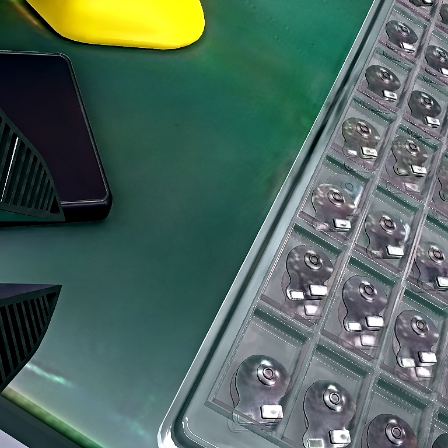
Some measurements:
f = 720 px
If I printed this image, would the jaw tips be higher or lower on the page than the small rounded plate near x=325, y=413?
Higher.
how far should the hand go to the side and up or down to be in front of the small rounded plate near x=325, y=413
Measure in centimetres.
7.1 centimeters right / 5.9 centimeters down.
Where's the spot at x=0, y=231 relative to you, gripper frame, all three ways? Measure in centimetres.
4.2 centimeters left / 0.6 centimeters up / 6.6 centimeters forward.
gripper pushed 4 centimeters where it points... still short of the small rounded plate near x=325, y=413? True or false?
True.
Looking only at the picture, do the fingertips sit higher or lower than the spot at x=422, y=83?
Lower.
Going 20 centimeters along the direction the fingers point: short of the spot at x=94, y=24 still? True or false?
False.
